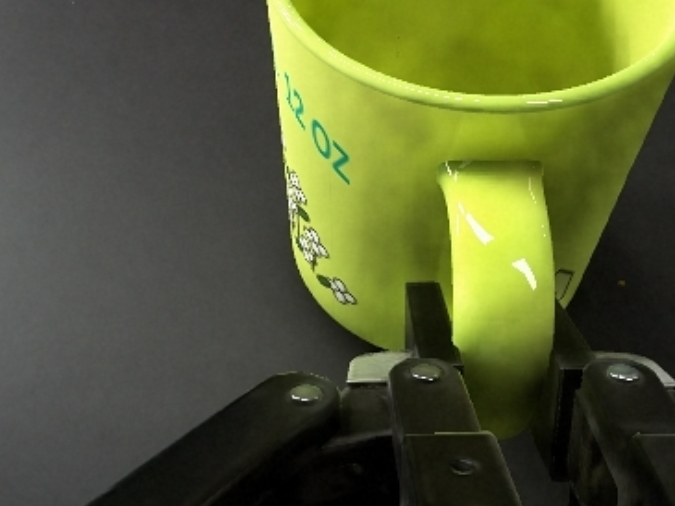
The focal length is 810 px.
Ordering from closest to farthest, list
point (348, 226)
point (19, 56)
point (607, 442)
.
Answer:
point (607, 442), point (348, 226), point (19, 56)

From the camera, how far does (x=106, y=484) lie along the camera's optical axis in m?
0.20

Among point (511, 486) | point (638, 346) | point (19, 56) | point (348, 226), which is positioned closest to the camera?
point (511, 486)

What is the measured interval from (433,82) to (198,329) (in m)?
0.10

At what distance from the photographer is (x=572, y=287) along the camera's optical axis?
0.679ft

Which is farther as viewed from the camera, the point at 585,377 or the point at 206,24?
the point at 206,24

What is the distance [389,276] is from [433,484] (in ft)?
0.31

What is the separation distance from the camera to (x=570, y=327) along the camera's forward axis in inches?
5.72

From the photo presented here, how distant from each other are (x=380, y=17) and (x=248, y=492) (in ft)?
0.49

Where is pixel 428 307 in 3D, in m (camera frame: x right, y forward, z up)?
(0.017, 0.152, -0.010)

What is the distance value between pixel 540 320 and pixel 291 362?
3.66 inches

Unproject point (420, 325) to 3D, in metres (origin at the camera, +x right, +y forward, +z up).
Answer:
(0.015, 0.145, -0.013)

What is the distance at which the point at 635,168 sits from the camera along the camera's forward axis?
0.25m

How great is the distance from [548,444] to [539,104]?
57 millimetres

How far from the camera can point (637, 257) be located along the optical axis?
9.13 inches

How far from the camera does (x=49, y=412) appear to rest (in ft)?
0.68

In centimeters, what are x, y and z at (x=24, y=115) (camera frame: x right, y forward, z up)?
(-10.5, 26.7, 4.6)

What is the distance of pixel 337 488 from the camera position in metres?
0.12

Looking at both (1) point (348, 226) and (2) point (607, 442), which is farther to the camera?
(1) point (348, 226)

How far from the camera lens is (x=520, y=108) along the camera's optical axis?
13.4 centimetres

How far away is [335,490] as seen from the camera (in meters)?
0.12

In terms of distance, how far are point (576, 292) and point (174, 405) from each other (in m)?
0.11

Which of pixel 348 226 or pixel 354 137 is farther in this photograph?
pixel 348 226
